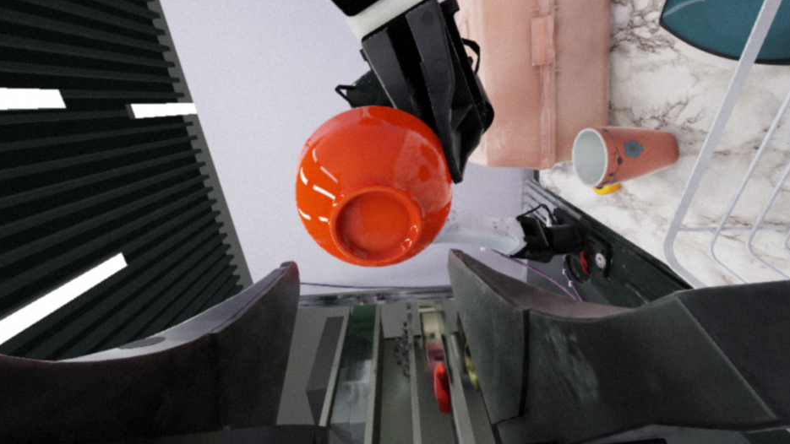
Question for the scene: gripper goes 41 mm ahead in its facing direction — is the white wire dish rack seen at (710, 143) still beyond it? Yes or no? yes
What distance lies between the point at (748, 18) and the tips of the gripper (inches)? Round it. 16 in
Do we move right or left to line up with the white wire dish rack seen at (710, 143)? right
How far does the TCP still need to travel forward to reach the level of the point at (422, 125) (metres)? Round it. 0.09 m
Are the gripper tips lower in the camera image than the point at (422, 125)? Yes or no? yes
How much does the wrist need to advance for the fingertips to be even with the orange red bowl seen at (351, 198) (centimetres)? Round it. 3 cm
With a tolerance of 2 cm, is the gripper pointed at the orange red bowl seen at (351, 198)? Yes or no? yes
